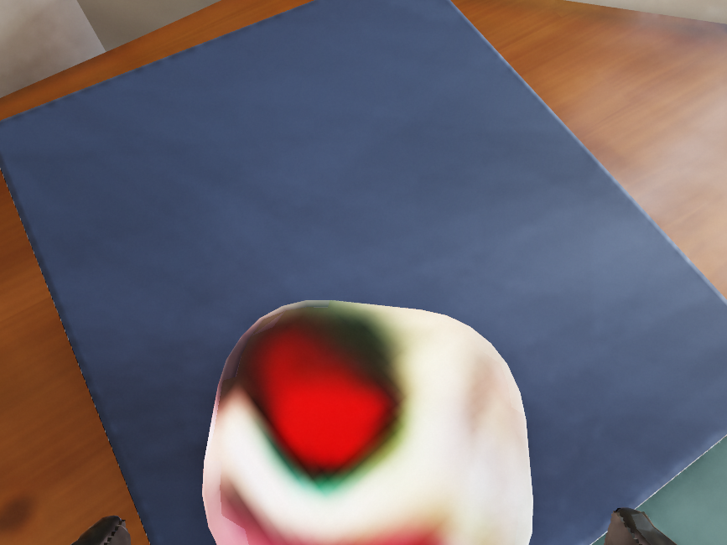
pixel [0, 151] offset from gripper (L/R) (inches) = left 5
Own-frame vertical TCP shift toward pixel [0, 151] = up
pixel [0, 151] depth value (inches) = 6
